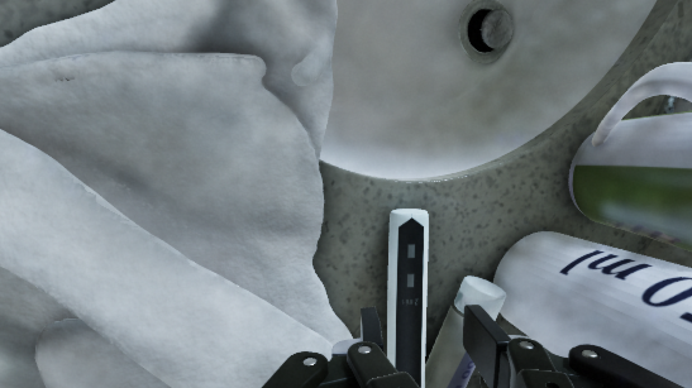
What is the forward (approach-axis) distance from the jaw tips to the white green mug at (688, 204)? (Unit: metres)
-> 0.012 metres
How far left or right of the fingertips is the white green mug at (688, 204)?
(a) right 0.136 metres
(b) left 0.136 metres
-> (a) right 0.136 metres
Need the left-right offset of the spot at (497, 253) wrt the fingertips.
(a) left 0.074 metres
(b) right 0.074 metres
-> (b) right 0.074 metres
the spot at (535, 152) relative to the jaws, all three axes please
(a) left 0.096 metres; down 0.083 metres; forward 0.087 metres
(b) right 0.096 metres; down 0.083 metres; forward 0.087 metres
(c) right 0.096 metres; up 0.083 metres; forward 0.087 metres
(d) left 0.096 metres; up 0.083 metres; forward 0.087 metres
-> (c) right 0.096 metres; up 0.083 metres; forward 0.087 metres
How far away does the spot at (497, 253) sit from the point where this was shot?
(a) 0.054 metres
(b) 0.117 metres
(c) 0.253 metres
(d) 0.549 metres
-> (c) 0.253 metres
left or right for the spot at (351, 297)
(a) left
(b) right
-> (a) left
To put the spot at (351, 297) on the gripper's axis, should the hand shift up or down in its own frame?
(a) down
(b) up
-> (a) down
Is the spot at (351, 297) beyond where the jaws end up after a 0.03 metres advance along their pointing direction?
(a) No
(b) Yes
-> (b) Yes
